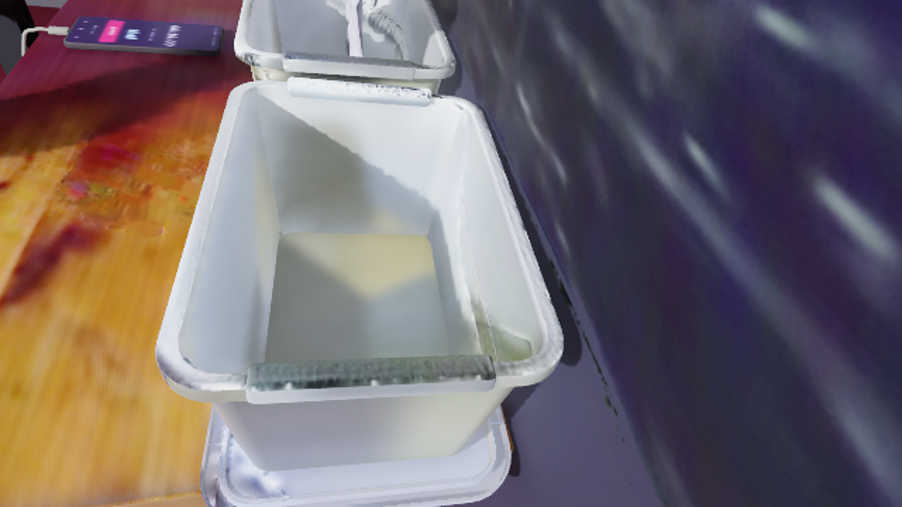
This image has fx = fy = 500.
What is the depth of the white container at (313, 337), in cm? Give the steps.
Physical size ≈ 24.3 cm
Edge pixels: (336, 80), (369, 463)
Size in the image = sqrt((369 - 336)^2 + (463 - 80)^2) = 384 px
Depth = focal length * physical size / size in the image = 500 * 24.3 / 384 = 31.6 cm
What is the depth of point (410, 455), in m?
0.292
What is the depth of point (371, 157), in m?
0.379
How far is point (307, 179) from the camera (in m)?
0.383
